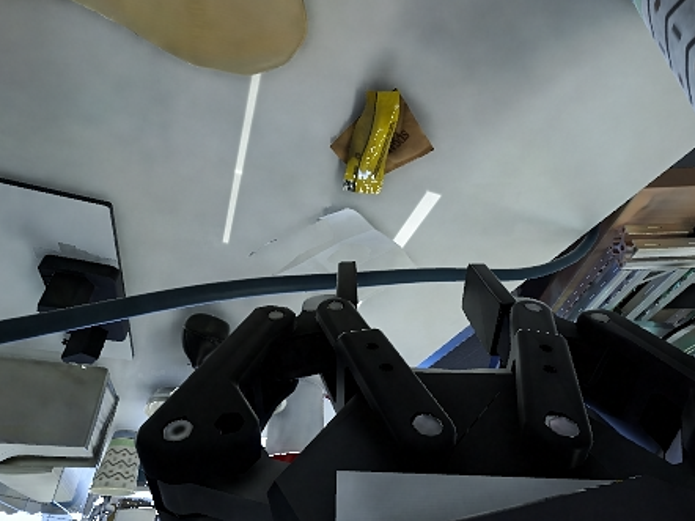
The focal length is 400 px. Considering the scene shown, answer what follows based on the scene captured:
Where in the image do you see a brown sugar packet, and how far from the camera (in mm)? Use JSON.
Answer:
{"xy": [408, 126], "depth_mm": 266}

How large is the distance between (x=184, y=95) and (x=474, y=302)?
0.213 metres

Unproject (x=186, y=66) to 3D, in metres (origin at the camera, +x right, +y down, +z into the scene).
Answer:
(-0.093, -0.109, 0.242)

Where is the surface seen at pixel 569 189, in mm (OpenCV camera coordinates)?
(174, -53, 323)

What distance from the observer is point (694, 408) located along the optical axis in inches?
3.37

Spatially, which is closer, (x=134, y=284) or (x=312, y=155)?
(x=312, y=155)

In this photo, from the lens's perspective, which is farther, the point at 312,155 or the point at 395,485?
the point at 312,155

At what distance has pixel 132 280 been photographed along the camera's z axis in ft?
1.311

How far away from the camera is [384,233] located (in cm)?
35.6

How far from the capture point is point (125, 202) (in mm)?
319

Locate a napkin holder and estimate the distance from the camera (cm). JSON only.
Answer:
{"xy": [35, 484], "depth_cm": 55.2}

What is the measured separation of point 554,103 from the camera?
26.6cm

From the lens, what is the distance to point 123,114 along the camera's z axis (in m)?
0.263

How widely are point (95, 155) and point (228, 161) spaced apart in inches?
3.59

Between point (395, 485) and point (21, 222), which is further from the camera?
point (21, 222)

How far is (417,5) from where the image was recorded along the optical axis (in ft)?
0.728

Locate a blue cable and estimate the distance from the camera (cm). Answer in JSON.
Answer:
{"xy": [121, 307], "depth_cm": 15.7}

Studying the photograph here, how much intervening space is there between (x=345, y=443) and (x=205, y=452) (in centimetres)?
2.7

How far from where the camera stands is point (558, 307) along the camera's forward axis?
606 mm

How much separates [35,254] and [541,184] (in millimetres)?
432
